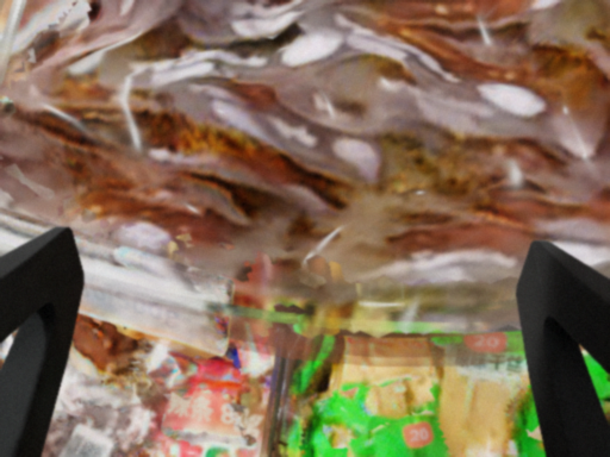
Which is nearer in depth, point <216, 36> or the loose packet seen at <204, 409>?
point <216, 36>
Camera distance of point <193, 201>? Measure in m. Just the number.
0.173
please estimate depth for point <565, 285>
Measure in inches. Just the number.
4.0
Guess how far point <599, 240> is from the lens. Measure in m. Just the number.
0.153
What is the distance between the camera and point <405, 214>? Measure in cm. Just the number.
18.2
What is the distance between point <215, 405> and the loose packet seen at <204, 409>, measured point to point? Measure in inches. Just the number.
0.3
